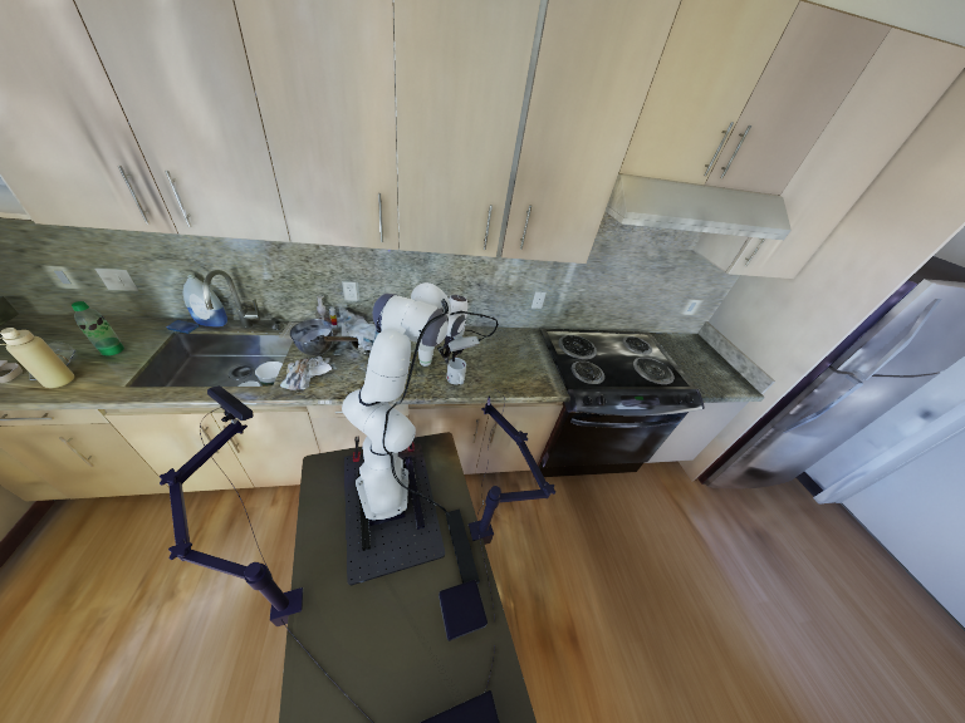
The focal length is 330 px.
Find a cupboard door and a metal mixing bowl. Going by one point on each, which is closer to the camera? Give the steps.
Cupboard door: pixel (304, 96), depth ≈ 103.0 cm
Metal mixing bowl: pixel (304, 328), depth ≈ 169.4 cm
Depths: 103.0 < 169.4
Closer to the camera: cupboard door
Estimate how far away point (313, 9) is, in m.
0.916
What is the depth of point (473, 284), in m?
1.880
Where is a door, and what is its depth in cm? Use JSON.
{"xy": [754, 147], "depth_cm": 133.0}
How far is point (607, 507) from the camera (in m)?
2.218
